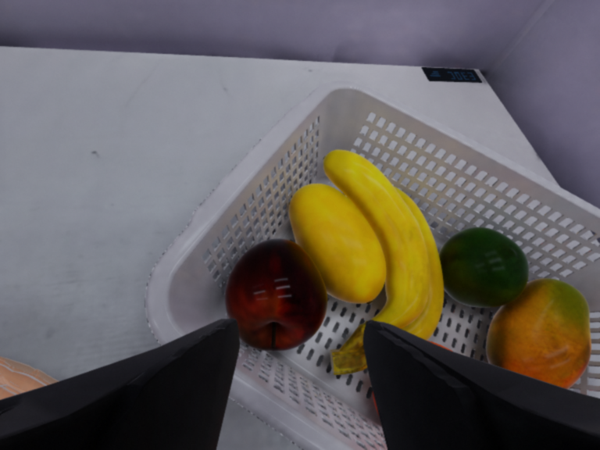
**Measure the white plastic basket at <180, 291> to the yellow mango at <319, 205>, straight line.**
5.0 inches

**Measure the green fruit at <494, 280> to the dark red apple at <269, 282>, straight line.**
7.5 inches

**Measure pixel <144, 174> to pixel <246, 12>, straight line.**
10.4 inches

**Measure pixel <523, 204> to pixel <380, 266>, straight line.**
6.1 inches

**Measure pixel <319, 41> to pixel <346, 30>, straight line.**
1.7 inches

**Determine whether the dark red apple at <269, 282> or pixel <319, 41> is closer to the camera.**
the dark red apple at <269, 282>

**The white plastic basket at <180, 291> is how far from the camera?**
6.9 inches

